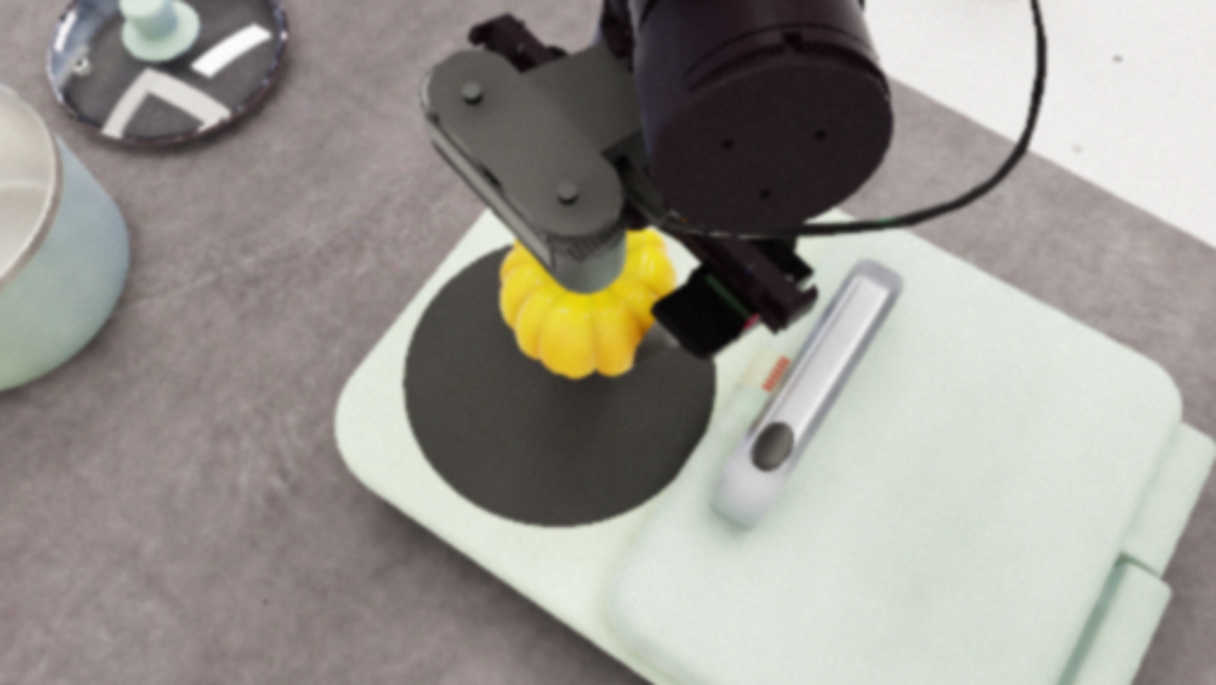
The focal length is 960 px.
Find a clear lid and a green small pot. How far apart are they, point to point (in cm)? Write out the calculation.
Clear lid: at (195, 66), depth ≈ 61.6 cm
Green small pot: at (23, 270), depth ≈ 49.5 cm
Difference across the image ≈ 15.1 cm
Depth difference = 61.6 − 49.5 = 12.1 cm
Total distance = √(difference across the image² + depth difference²) = √(15.1² + 12.1²) = 19.3 cm
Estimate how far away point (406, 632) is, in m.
0.501
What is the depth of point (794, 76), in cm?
22.3
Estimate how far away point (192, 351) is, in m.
0.563
